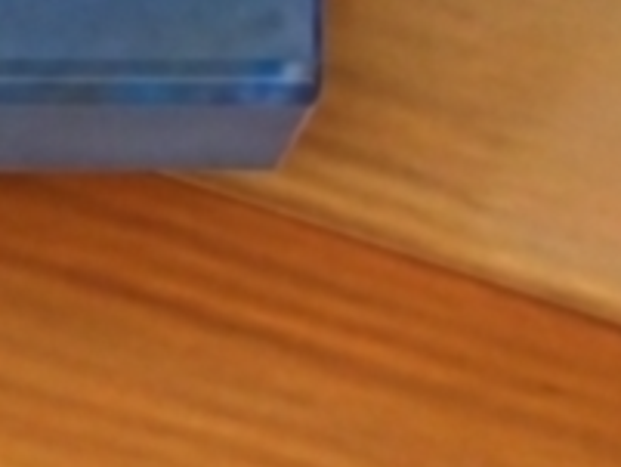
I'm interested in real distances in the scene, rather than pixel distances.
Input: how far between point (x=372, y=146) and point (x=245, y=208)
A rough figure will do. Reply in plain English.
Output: distance from point (x=372, y=146) to point (x=245, y=208) is roughly 1 centimeter
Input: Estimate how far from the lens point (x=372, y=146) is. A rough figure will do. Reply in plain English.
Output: The image puts point (x=372, y=146) at a depth of 16 centimeters.
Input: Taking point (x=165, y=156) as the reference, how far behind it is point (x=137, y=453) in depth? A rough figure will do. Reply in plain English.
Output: From the viewpoint, point (x=137, y=453) is farther than point (x=165, y=156) by approximately 3 centimeters.
